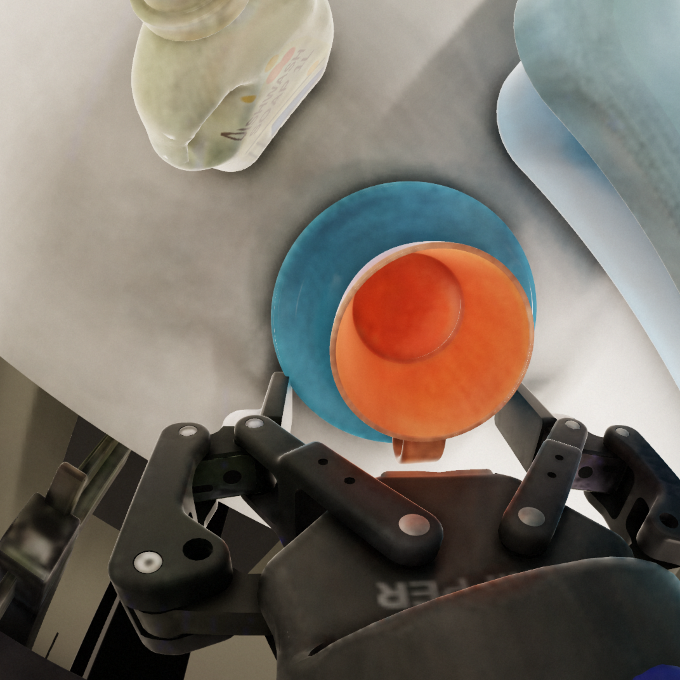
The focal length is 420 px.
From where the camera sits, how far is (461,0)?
11.6 cm

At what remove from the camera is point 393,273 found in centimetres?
14.2

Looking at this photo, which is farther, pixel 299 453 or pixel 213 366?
pixel 213 366

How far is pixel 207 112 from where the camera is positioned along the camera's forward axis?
70 millimetres

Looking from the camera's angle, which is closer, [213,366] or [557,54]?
[557,54]

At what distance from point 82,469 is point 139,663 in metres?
0.175

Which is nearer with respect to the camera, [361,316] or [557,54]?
[557,54]

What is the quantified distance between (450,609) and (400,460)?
9.2 centimetres

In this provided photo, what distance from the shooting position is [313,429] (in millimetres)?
171

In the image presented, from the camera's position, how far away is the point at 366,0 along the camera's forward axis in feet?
0.382

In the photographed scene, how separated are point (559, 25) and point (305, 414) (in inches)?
6.10

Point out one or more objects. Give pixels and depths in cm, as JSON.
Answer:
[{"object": "beige toy bottle", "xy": [188, 72], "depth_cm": 5.8}, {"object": "orange cup", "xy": [414, 366], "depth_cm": 15.1}]

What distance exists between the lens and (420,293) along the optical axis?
0.474 ft

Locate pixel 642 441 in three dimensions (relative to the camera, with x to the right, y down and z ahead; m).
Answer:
(0.097, 0.031, 0.106)

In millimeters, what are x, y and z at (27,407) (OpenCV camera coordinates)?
(-922, 191, 973)

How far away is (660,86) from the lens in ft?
0.126

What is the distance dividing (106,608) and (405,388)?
953 millimetres

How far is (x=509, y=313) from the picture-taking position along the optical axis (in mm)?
118
